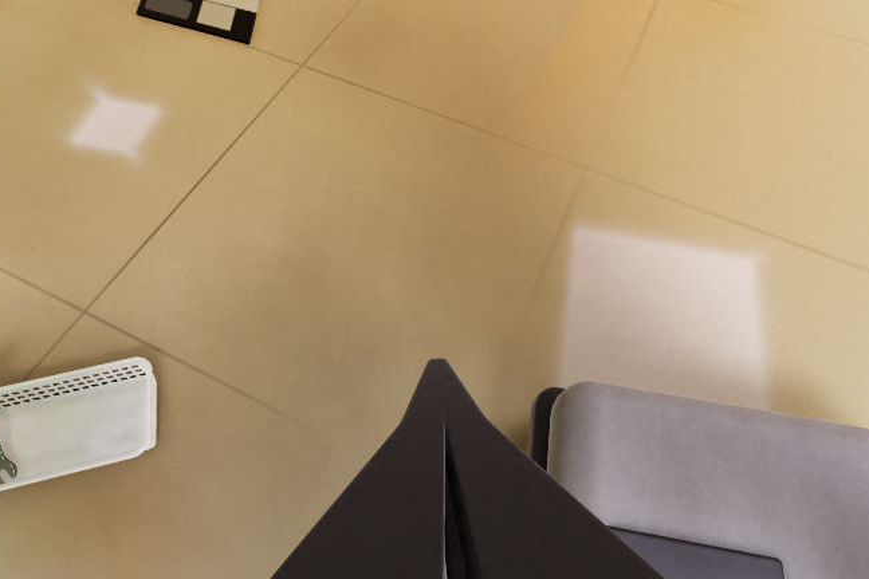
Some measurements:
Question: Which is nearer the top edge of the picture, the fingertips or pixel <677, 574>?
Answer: the fingertips

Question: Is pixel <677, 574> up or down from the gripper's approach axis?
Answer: down

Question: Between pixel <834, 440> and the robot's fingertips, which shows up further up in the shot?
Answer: the robot's fingertips

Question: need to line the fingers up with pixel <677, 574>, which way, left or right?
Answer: right

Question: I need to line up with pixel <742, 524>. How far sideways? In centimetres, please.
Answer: right: 27.1 cm

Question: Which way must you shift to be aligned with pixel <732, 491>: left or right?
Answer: right

